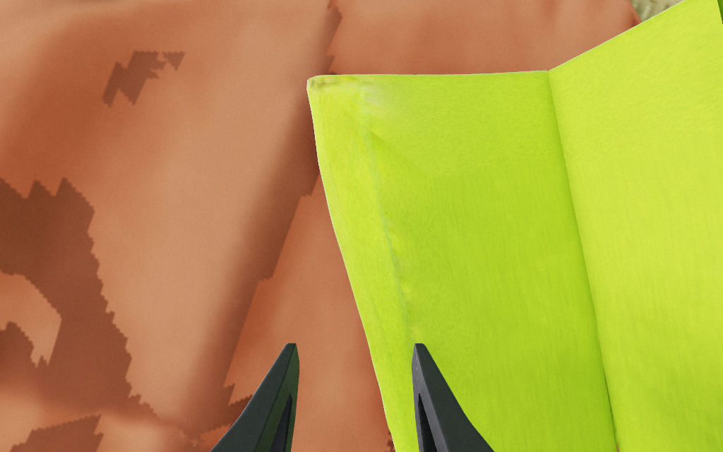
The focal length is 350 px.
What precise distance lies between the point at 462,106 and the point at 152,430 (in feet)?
0.742

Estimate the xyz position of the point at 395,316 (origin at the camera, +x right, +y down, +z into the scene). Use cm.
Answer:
(1.6, 4.3, 16.5)

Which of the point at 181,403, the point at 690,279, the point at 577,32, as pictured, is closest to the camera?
the point at 690,279

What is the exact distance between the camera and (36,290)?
171 mm

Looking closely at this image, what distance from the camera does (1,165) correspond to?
0.528 feet

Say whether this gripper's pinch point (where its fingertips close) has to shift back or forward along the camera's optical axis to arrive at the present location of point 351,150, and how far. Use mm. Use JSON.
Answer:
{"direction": "forward", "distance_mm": 42}

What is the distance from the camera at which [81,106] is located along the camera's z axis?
0.556 feet

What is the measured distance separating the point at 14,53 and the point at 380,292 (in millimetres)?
201

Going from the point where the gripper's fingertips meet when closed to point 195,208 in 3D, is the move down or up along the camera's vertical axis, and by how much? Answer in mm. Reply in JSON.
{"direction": "up", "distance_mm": 53}

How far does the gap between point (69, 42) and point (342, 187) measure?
5.71 inches

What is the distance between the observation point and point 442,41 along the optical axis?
202 mm

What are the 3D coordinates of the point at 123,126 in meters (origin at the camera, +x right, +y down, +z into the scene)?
(-0.120, -0.050, 0.176)

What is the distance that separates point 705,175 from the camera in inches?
5.55

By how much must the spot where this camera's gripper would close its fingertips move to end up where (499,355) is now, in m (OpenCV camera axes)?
(0.072, 0.021, 0.054)

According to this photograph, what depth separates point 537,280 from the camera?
0.594 ft

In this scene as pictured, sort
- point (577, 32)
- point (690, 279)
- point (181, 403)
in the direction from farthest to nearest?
point (577, 32), point (181, 403), point (690, 279)

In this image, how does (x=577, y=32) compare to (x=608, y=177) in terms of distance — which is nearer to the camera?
(x=608, y=177)

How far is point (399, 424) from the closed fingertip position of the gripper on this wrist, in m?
0.073

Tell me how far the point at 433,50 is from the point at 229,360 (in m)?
0.202

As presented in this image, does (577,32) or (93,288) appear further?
(577,32)

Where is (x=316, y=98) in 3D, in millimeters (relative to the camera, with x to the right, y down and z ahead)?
(-21, -60, 165)

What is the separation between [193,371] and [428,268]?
0.419 ft

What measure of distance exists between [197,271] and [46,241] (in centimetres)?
7.2

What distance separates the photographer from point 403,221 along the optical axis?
0.166m

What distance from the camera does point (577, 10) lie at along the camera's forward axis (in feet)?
0.692

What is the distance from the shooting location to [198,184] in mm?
180

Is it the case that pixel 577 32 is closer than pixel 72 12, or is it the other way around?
pixel 72 12
